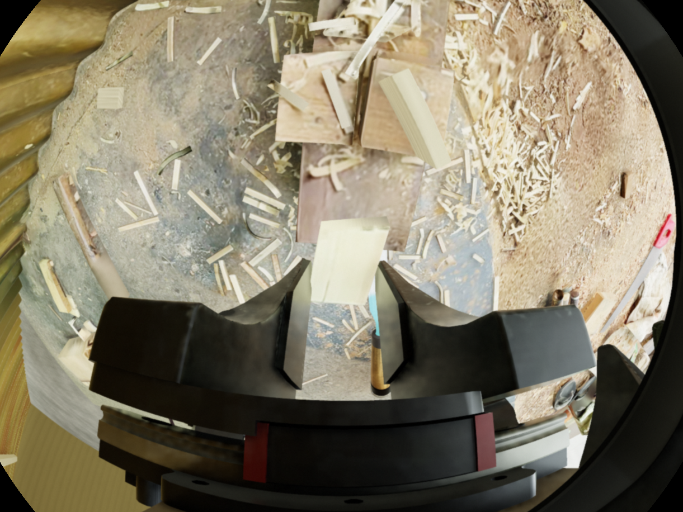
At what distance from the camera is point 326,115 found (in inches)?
4.98

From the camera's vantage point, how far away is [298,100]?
0.120m

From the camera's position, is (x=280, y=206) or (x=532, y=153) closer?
(x=280, y=206)

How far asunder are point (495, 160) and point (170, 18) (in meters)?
0.398

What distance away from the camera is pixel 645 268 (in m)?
0.563

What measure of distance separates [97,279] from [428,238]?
17.90 inches

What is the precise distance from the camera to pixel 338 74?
0.115m

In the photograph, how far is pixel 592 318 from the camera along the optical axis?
1.918 feet

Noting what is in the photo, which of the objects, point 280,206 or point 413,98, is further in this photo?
point 280,206

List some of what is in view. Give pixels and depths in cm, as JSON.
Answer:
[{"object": "offcut", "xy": [342, 261], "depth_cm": 13.9}]

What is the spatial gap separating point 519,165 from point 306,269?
366 millimetres

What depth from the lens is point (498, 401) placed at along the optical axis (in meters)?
0.376

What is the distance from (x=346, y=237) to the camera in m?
0.131

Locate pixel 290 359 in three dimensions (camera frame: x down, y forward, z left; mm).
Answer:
(36, 90, 18)

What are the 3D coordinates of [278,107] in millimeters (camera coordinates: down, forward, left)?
(-76, 123, 32)

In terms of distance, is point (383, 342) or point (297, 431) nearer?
point (297, 431)

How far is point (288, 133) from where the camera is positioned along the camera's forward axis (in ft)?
0.427

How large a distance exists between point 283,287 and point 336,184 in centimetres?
8.4
